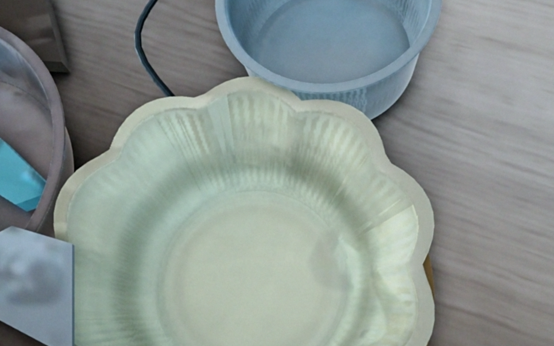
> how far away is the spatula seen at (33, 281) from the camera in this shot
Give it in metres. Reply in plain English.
The photo places the spatula seen at (33, 281) at a depth of 0.17 meters.
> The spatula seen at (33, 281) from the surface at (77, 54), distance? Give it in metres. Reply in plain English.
Going straight from the spatula seen at (33, 281) to the surface at (77, 54) covers 0.11 meters.
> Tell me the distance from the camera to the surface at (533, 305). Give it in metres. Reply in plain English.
The photo places the surface at (533, 305) at a depth of 0.20 meters.
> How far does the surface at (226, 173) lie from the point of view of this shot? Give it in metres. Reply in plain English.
In this image, the depth of the surface at (226, 173) is roughly 0.21 meters.
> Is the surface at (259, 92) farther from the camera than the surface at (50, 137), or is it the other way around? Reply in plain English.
Checking the surface at (259, 92) against the surface at (50, 137), the farther from the camera turns out to be the surface at (50, 137).
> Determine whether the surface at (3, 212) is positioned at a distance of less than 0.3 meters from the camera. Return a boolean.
True
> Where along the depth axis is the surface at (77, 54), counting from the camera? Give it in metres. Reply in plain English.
The distance between the lens and the surface at (77, 54) is 0.25 meters.
